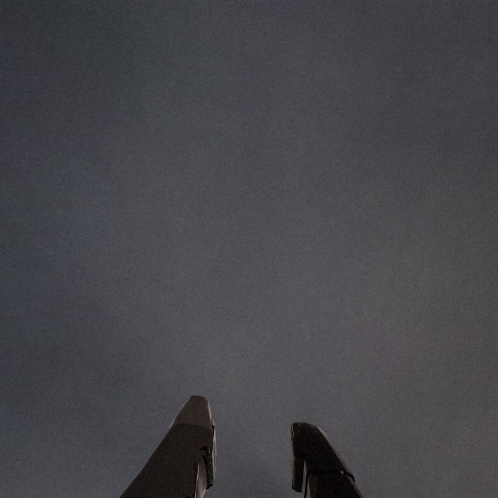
If we only count the gripper's forward direction, how far is the spot at <269, 410> from the fingertips?

approx. 8.8 cm

Would you say the spot at <320, 14> is less than 6 cm from the gripper's fingertips?

nope

Quick one: is the spot at <269, 410> leftward of the tool tip?

nope

Should the hand be moved left or right to match up with the spot at <32, 456>?

left

What advance is still needed to bring the fingertips level with the spot at <32, 456>?

approx. 8.4 cm

